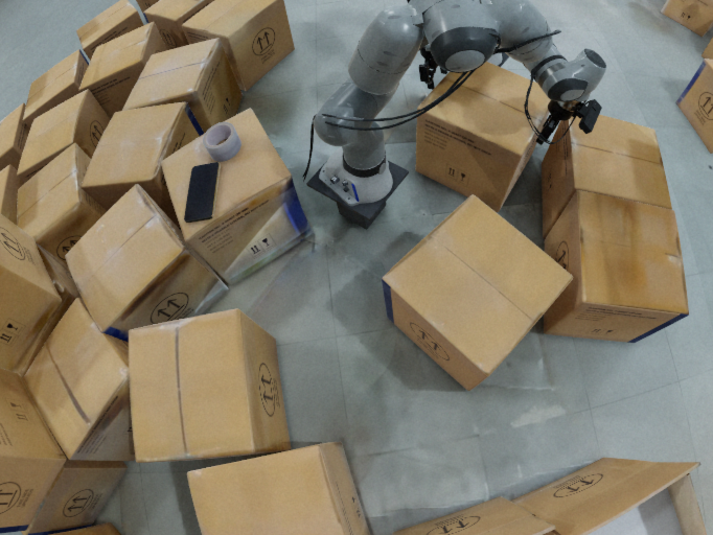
shallower of the brown box seen at (247,242) and the open box seen at (630,485) = open box
shallower of the point at (549,474) and the point at (15,413) = point at (15,413)
shallower of the point at (631,259) and the point at (610,486) = point at (610,486)
the open box seen at (630,485) ↔ the brown box seen at (247,242) distance (millimetres) = 1187
depth of the point at (527,259) (millimetres) = 941
depth to the point at (39,363) (millimetres) = 982
the point at (142,426) depth estimate (millimetres) = 880
measured distance the point at (39,363) to the point at (610,486) (millimetres) = 1556
